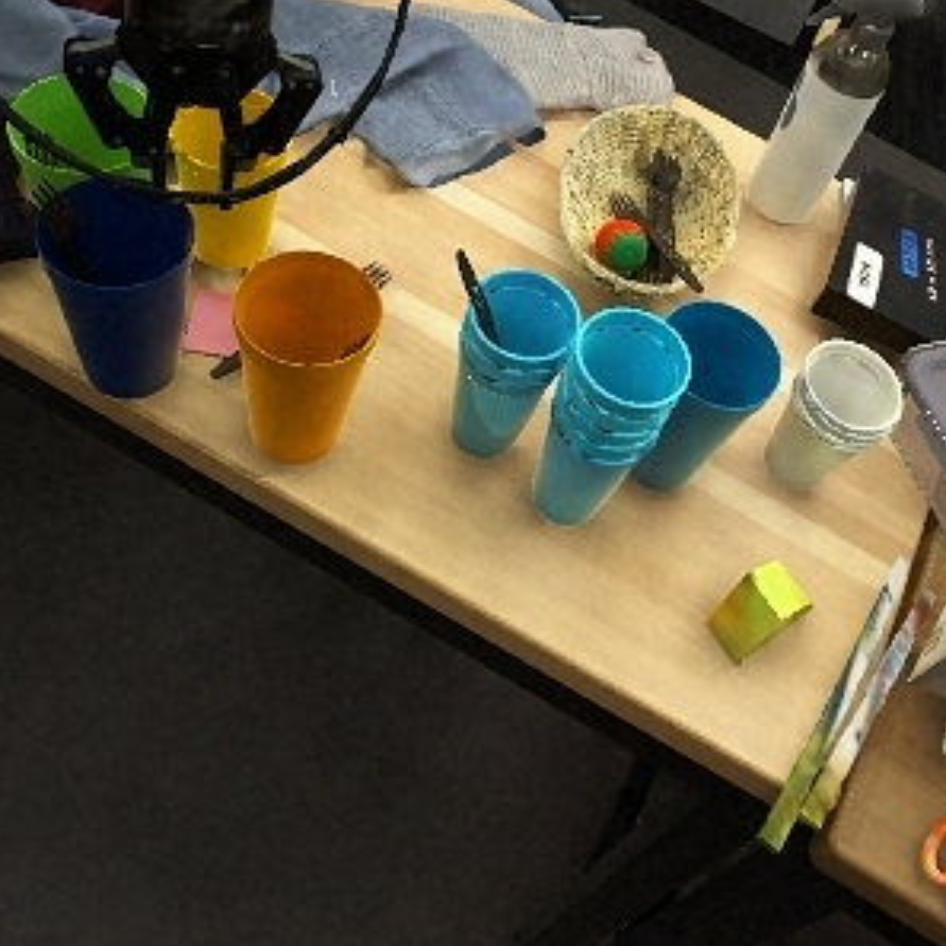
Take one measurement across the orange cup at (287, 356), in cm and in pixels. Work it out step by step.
True size ≈ 7.6 cm
Edges: (242, 356), (366, 356)
Apparent size = 366 - 242 = 124 px
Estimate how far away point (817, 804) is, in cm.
76.4
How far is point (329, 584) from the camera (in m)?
1.763
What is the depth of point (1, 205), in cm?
84.1
